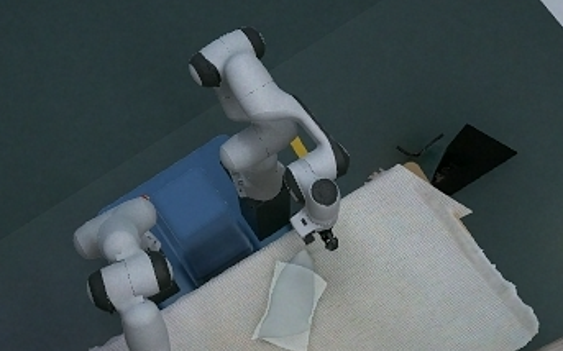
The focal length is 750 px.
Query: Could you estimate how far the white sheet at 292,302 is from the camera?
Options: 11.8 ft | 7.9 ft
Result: 7.9 ft
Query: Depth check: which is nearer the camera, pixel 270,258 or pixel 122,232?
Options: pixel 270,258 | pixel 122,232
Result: pixel 122,232
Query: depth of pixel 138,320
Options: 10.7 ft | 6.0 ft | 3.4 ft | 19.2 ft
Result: 6.0 ft
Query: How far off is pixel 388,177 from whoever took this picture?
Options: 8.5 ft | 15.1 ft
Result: 8.5 ft
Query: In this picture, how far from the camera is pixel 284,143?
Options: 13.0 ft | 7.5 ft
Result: 7.5 ft
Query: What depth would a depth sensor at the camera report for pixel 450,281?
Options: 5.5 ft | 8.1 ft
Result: 8.1 ft
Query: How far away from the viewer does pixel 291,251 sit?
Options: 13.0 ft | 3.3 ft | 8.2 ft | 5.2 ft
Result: 8.2 ft
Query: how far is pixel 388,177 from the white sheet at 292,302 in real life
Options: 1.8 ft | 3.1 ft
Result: 1.8 ft
